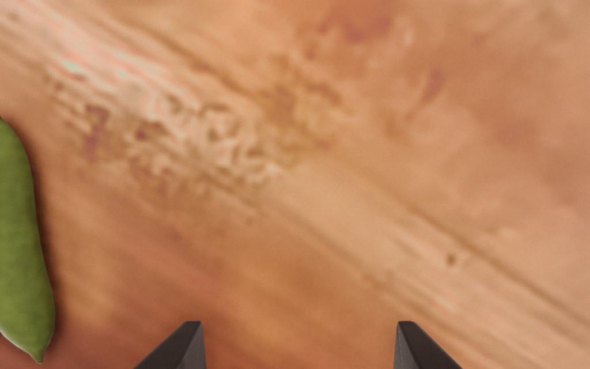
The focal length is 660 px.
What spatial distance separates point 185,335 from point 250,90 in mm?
45

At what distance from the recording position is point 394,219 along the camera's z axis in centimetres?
12.6

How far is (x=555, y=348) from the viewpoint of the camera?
13.2cm

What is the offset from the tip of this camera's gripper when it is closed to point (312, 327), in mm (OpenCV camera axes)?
(3, 0, 16)

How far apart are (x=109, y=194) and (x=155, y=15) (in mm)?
35

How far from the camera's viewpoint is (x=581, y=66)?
11.8cm

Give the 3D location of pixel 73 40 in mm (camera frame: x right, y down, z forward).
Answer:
(-40, -26, 119)

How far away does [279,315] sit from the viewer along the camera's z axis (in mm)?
132

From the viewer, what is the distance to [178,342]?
10.1 centimetres

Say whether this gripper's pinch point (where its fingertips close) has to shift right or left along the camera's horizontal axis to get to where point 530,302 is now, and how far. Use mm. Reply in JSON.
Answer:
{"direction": "right", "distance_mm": 46}

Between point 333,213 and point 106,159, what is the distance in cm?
4.4

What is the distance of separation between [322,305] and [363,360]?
0.015 meters

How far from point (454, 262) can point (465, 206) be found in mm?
11

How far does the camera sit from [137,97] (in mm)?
121

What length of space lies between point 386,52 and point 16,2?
0.067 metres

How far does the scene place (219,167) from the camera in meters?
0.124

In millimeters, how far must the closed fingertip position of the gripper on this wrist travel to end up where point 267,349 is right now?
19

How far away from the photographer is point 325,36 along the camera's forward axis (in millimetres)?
117

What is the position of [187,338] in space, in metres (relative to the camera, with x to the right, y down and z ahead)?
(-0.017, 0.024, 0.103)

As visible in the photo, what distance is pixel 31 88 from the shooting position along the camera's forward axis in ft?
0.397

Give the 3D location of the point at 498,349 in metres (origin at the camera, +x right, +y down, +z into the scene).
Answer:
(0.041, 0.033, 0.133)
